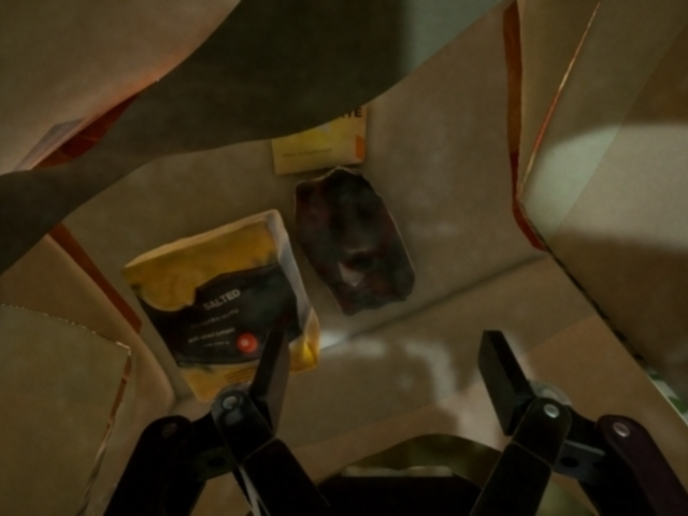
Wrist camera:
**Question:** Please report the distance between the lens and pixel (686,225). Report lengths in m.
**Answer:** 0.122

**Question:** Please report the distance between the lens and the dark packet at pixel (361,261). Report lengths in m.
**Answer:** 0.367

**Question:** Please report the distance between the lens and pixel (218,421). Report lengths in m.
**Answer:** 0.107

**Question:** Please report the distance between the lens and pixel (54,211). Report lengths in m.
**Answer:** 0.127

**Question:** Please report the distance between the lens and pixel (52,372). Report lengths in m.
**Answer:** 0.232

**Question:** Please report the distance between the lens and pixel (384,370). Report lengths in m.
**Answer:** 0.379

